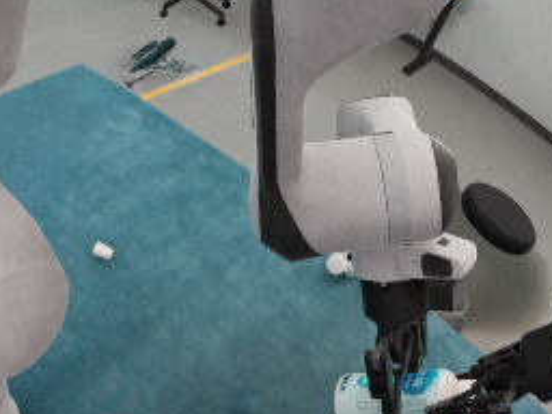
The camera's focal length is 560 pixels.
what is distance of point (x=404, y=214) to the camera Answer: About 44.3 cm.
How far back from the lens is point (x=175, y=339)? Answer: 71.9 cm or so.
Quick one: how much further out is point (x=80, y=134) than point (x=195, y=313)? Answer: Around 20.7 cm, I think.
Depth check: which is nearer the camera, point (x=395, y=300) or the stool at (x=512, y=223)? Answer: Point (x=395, y=300), I think.
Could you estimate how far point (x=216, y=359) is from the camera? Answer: Looks like 72.1 cm.
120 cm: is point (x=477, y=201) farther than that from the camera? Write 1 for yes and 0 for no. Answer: 1
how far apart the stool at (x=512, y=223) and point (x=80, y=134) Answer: Approximately 137.3 cm.
